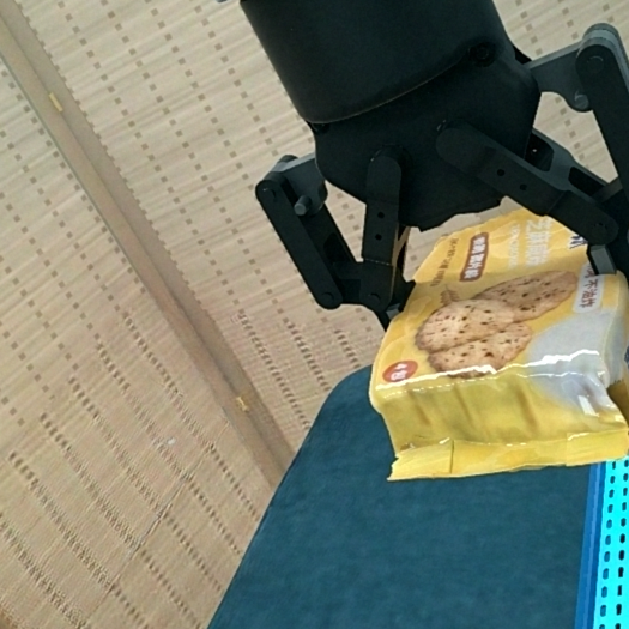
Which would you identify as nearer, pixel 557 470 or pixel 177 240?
pixel 557 470

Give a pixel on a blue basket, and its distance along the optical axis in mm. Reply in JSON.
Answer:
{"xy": [612, 501], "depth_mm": 502}

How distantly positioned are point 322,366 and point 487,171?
113.6cm

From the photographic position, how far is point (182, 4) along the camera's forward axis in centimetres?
119.8

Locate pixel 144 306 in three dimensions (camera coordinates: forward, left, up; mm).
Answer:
(1367, 259, 13)

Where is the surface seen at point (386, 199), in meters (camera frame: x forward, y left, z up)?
(0.315, -0.025, 0.041)

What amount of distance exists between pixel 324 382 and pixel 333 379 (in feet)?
0.057

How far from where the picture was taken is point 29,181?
1247mm

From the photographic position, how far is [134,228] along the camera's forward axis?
1.354m

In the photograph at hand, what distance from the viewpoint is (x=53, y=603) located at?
3.935 feet

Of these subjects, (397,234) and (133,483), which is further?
(133,483)

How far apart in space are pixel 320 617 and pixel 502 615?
0.154 metres

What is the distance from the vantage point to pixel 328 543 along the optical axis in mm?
774

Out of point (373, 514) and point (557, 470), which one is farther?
point (373, 514)

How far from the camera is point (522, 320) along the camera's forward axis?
1.011 ft

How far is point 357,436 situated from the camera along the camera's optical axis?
90.4cm

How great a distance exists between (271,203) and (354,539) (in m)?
0.485

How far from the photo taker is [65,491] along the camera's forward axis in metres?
1.231

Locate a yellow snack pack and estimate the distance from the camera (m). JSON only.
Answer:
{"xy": [463, 383], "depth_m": 0.297}
